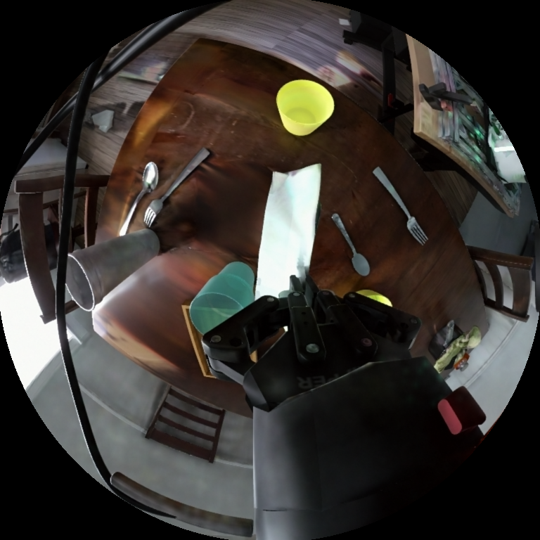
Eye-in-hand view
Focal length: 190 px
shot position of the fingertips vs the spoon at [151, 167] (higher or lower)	Lower
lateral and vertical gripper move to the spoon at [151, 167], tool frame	0.24m to the left / 0.16m up
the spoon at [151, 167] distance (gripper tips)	0.34m
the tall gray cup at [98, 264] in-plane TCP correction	0.26m to the left / 0.02m up
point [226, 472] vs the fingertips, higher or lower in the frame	Lower
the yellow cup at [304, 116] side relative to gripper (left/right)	Right
